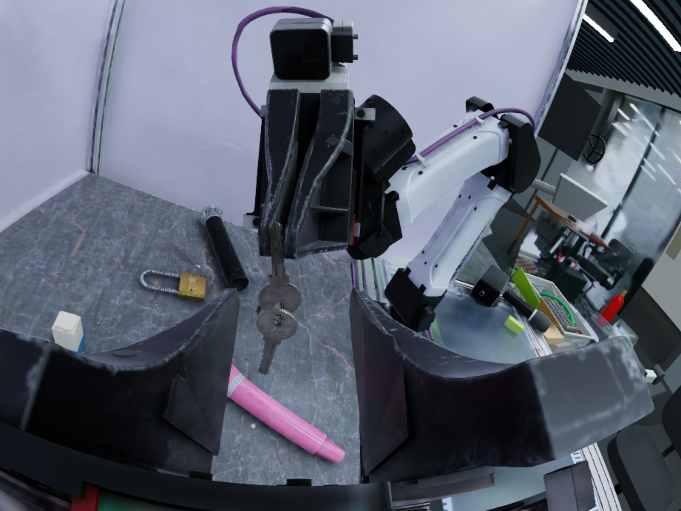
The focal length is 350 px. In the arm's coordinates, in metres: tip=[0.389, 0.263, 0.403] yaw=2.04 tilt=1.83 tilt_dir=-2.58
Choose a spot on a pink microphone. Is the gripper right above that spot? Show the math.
Pink microphone: at (277, 414)
Spot straight below the gripper: (201, 492)
Offset right in the picture ~ 0.074 m
Offset up in the picture ~ 0.113 m
Picture right, in the arm's axes = (cos(yaw), sin(yaw)) = (cos(2.04), sin(2.04)) = (-0.452, 0.892)
Picture up, in the arm's axes = (-sin(yaw), cos(yaw)) = (-0.892, -0.452)
Move = offset right * picture right + offset up * picture up = 0.074 * (-0.452, 0.892) + 0.113 * (-0.892, -0.452) = (-0.134, 0.015) m
Goal = tip + move = (0.389, 0.263) + (-0.134, 0.015) = (0.255, 0.278) m
Length of the move = sqrt((-0.134)**2 + 0.015**2) = 0.135 m
Lined up (within 0.02 m)? 0.135 >= 0.02, so no
